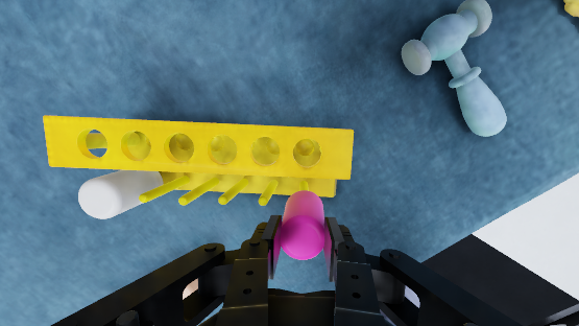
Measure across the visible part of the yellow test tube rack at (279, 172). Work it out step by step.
True size ≈ 22.6 cm
Edge pixels: (48, 157), (350, 171)
Size in the image = √((350 − 48)² + (171 − 157)²) = 302 px
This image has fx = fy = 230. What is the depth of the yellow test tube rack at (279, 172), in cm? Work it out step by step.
Depth = focal length × true size ÷ size in the image = 230 × 22.6 ÷ 302 = 17.2 cm
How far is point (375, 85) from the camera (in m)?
0.248
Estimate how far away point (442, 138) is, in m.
0.256
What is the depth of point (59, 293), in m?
0.295
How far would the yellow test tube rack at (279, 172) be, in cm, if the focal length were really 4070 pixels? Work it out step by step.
Depth = focal length × true size ÷ size in the image = 4070 × 22.6 ÷ 302 = 304.6 cm
